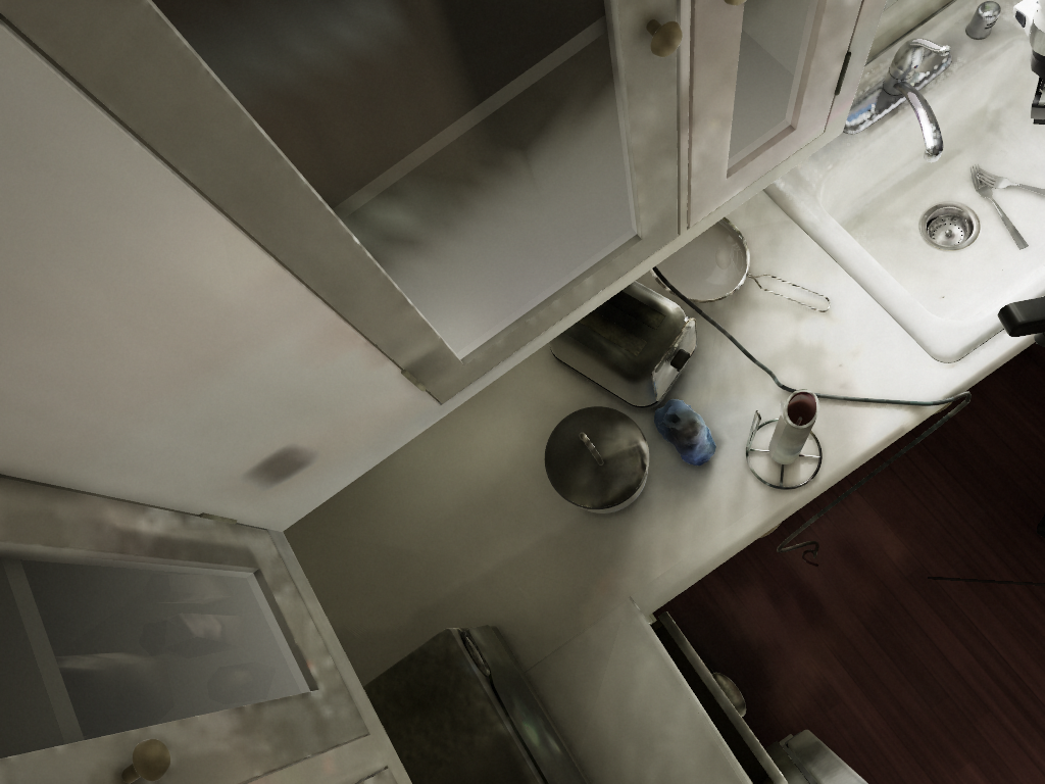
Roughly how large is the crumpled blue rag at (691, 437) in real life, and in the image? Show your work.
True size ≈ 12.1 cm
Endpoints: (663, 406), (710, 458)
Size in pixels = sqrt((710 - 663)^2 + (458 - 406)^2) = 70 px
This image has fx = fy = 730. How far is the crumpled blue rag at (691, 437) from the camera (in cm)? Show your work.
Distance from the camera = focal length * true size / size in pixels = 730 * 12.1 / 70 = 126.2 cm
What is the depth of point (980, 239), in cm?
149.5
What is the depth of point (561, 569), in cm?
128.9
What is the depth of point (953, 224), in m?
1.55
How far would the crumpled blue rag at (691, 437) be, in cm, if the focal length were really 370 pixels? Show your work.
Distance from the camera = focal length * true size / size in pixels = 370 * 12.1 / 70 = 64.0 cm
